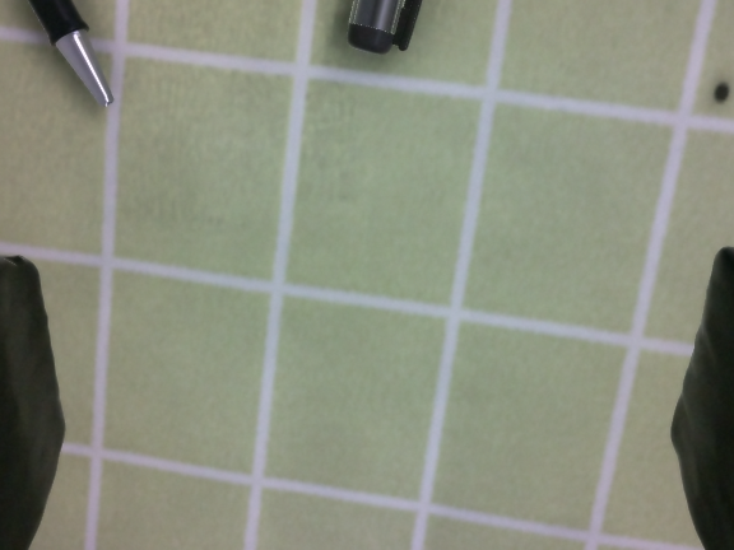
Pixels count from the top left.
1. Would you say the black pen at (64, 31) sits under 37 cm away from the camera?
yes
2. Please compute the straight-line distance between point (590, 173) and point (435, 321). In cm, please.
4.5
3. Is it more than 30 cm from the camera to point (435, 321)?
no
4. Identify whichever of point (15, 408) and point (558, 316) lies farther from the camera.
point (558, 316)
5. dist point (15, 408) to the black pen at (64, 31)? In cm, please.
11.7
6. Could you estimate how far point (162, 478) is from the camera? In cm, please.
19.2
7. Estimate depth: point (337, 287). In cm, please.
17.8
